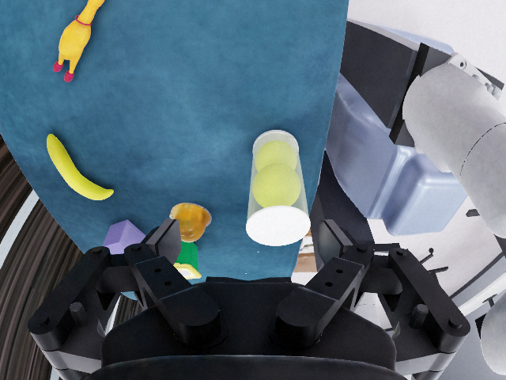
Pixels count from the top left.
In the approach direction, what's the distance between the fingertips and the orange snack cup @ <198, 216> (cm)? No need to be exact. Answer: 32
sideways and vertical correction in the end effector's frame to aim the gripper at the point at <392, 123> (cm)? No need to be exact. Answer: right 24 and up 8
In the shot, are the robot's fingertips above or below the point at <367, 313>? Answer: above
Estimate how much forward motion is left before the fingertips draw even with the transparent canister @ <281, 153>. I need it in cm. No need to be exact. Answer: 18
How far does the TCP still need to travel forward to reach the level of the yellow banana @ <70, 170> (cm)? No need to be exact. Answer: 25
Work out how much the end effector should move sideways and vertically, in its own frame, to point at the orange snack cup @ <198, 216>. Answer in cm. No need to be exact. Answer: left 10 and down 11
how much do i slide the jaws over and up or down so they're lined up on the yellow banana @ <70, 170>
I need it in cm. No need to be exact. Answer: left 36 and up 0
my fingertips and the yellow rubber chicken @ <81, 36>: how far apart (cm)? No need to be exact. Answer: 33
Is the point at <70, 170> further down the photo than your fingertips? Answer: no
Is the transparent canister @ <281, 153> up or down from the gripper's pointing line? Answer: up
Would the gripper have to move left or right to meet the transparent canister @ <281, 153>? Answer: right
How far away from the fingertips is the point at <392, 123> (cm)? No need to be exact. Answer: 34
